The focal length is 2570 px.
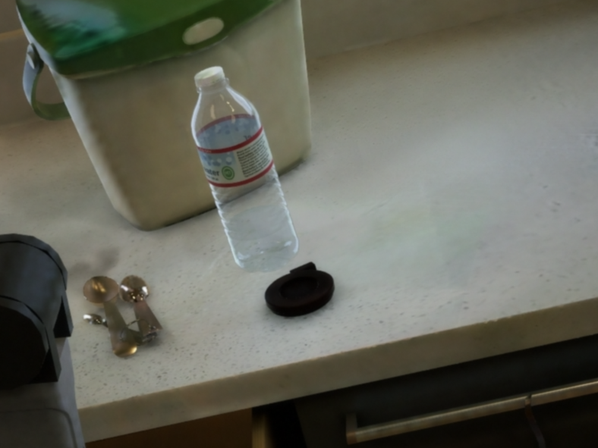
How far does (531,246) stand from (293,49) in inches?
13.52

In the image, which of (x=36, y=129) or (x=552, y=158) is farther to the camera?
(x=36, y=129)

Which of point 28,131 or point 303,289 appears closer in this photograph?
point 303,289

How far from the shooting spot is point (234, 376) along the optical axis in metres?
2.227

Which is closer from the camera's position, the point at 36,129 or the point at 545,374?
the point at 545,374

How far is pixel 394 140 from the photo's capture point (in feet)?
8.372

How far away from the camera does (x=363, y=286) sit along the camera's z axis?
230.9 centimetres

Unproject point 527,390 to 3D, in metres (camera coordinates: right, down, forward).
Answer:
(0.200, 0.146, 2.255)

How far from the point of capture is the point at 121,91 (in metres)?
2.415

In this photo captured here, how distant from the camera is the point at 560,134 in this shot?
247.7 centimetres

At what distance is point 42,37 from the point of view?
2409 mm

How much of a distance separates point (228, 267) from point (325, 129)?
0.268 meters

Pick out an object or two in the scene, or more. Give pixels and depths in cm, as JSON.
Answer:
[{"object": "black round lid", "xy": [298, 287], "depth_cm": 231.5}, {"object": "measuring spoons", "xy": [101, 286], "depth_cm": 241.1}, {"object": "clear water bottle", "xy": [247, 197], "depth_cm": 232.8}]

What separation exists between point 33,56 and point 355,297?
1.318 feet

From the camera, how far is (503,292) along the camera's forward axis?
224.1 centimetres

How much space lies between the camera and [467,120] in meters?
2.553

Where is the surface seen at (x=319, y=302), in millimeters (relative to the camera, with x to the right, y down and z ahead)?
(19, 70, 2286)

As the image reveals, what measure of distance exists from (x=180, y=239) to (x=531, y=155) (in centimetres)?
34.7
